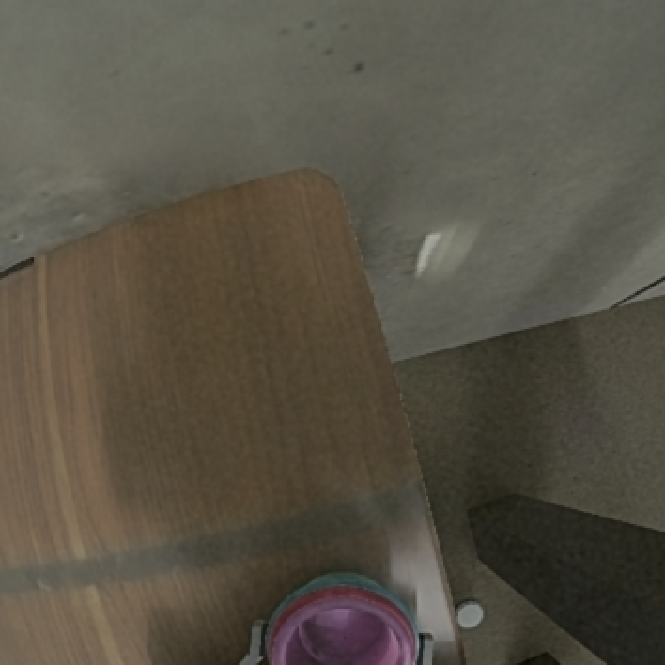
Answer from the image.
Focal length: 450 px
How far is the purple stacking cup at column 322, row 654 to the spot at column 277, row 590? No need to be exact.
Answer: 0.05 m
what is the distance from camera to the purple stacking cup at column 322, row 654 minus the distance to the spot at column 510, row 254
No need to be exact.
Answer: -0.34 m
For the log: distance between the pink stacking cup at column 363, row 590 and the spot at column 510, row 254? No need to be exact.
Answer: 0.48 m
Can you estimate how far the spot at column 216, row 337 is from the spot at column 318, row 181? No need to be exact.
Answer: 0.12 m
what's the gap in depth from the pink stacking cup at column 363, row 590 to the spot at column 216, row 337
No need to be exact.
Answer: 0.08 m
